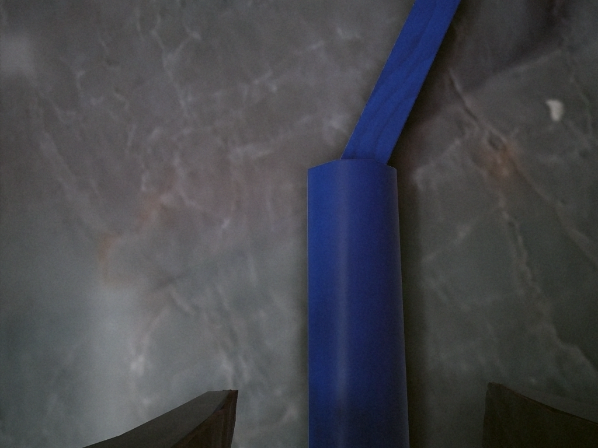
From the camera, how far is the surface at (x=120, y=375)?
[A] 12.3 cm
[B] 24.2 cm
[A]
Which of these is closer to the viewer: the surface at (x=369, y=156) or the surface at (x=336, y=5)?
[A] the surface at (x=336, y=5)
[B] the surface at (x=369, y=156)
[B]
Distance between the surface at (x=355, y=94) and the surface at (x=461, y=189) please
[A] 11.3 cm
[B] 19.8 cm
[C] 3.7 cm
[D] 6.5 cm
[C]
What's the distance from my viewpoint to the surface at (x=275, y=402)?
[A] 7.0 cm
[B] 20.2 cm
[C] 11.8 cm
[C]
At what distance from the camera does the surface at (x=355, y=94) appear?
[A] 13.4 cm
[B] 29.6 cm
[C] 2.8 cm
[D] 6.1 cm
[A]
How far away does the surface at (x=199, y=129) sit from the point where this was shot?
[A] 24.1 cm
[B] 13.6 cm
[B]
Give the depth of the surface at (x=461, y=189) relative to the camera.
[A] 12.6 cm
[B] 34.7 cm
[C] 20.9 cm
[A]
